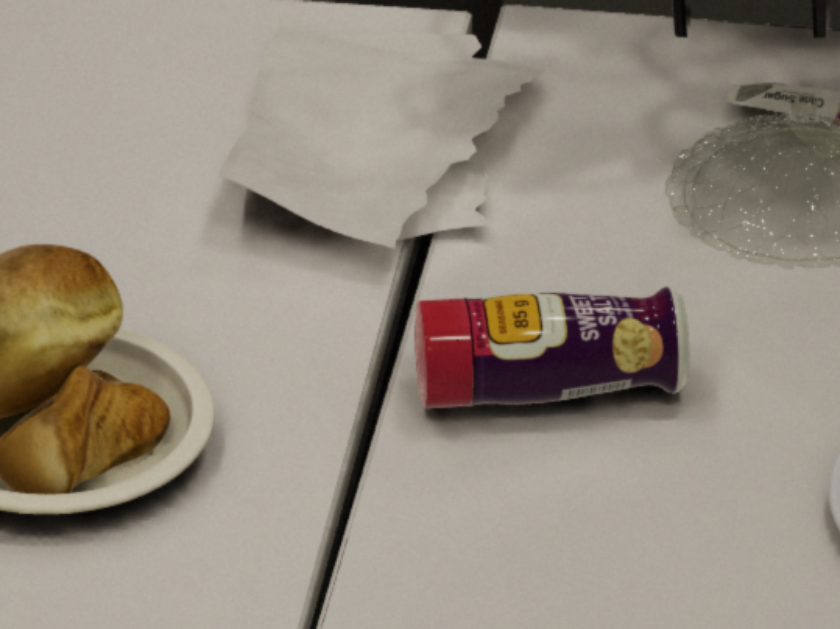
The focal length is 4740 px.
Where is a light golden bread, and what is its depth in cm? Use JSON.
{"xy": [74, 307], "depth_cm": 210.4}
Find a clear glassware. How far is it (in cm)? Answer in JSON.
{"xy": [781, 203], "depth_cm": 225.6}
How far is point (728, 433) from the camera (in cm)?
213.8
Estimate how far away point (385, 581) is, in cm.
205.0
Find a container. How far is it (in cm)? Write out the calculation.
Pixel: (599, 330)
Edges: (472, 351), (688, 338)
Apparent size = sqrt((688 - 472)^2 + (351 - 338)^2) = 216 px
Physical size: about 9.8 cm
Depth = focal length * physical size / apparent size = 4740 * 9.8 / 216 = 215.1 cm
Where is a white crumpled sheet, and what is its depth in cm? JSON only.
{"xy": [354, 94], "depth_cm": 237.3}
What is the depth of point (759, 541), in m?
2.07
